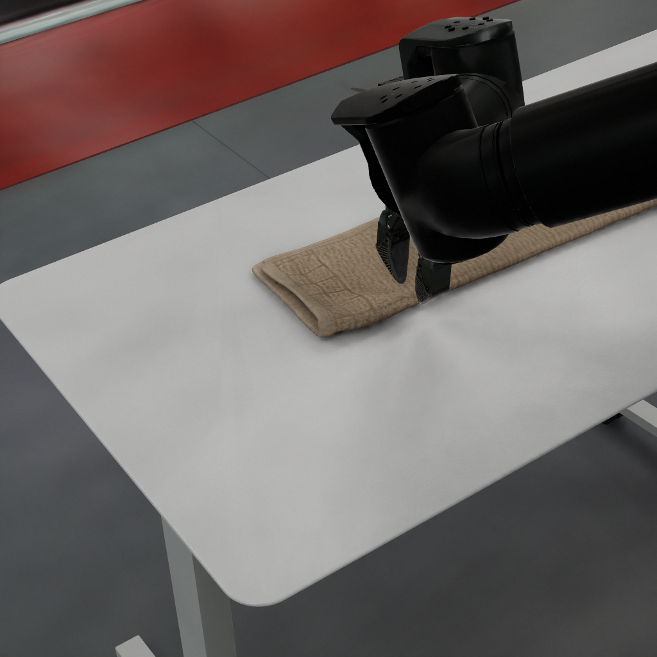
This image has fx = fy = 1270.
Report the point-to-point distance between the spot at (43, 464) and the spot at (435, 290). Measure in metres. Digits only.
1.27

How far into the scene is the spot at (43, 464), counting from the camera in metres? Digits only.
2.40

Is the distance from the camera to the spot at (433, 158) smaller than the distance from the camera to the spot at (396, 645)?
Yes.

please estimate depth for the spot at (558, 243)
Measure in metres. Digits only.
1.51

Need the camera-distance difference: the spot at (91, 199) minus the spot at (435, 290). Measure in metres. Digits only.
1.81

